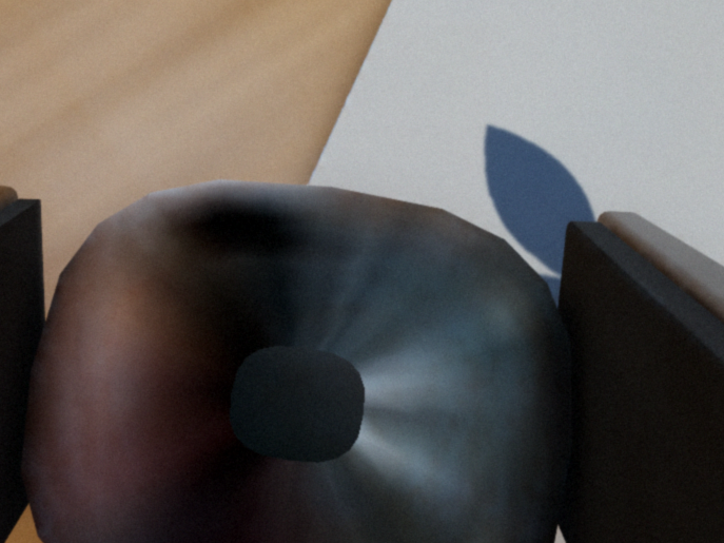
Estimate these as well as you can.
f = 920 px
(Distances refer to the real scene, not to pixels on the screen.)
Let me check the distance from the spot at pixel [96, 247] to the spot at pixel [198, 507]. Say it as you would aloud.
One inch

How far is the glossy black container located at [336, 380] from where the picture was taken? Say it as you would aloud.
Three inches

Determine the distance from the glossy black container located at [336, 380] to the spot at pixel [574, 83]. Say it as you would aloud.
Four inches

